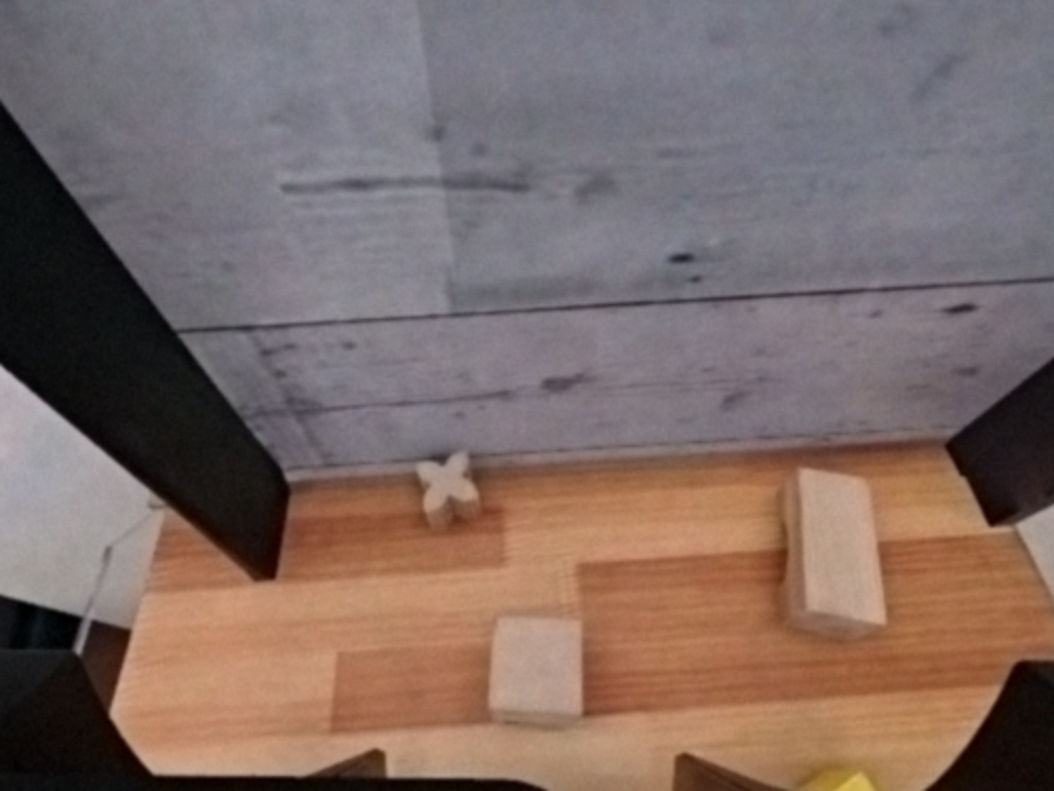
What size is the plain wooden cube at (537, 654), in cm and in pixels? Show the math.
Physical span ≈ 3.4 cm
Edges: (534, 723), (539, 616)
Apparent span = √((539 - 534)² + (723 - 616)²) = 107 px
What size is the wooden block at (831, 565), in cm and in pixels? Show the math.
Physical span ≈ 6.5 cm
Edges: (827, 472), (834, 634)
Apparent span = √((834 - 827)² + (634 - 472)²) = 162 px
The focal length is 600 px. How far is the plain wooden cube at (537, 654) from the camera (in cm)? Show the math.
Distance = focal length · physical span / apparent span = 600 · 3.4 / 107 = 19.1 cm
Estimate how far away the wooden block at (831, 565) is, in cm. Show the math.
Distance = focal length · physical span / apparent span = 600 · 6.5 / 162 = 24.1 cm
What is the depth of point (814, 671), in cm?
24.4
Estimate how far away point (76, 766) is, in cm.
4.9
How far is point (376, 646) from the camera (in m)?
0.252
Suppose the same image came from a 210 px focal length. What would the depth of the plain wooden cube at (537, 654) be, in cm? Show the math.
Distance = focal length · physical span / apparent span = 210 · 3.4 / 107 = 6.7 cm
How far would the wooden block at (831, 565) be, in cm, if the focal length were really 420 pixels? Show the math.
Distance = focal length · physical span / apparent span = 420 · 6.5 / 162 = 16.9 cm
